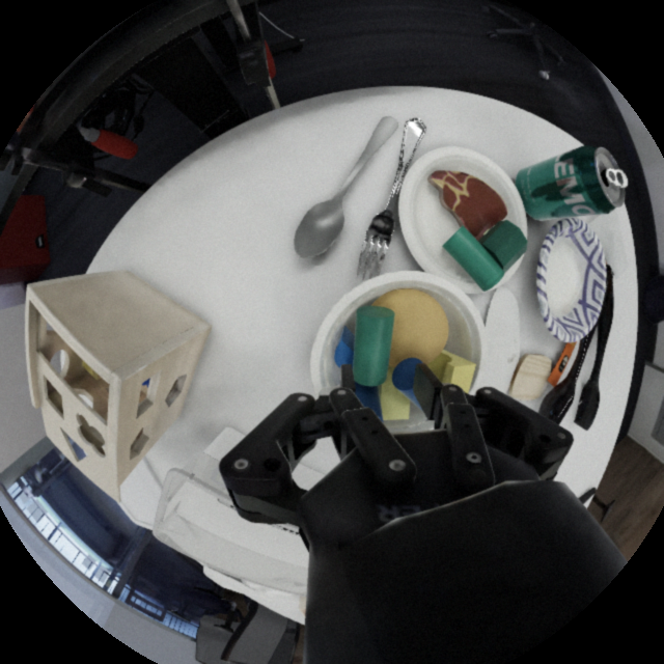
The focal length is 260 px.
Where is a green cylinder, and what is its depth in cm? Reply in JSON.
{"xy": [368, 353], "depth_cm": 19.5}
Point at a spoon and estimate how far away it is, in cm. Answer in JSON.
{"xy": [327, 213], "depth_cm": 22.3}
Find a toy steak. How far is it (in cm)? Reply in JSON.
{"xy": [483, 203], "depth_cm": 20.4}
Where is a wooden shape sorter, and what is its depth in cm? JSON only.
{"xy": [142, 320], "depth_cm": 18.0}
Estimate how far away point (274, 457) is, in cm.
7.6
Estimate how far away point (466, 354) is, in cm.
21.5
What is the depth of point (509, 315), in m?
0.248
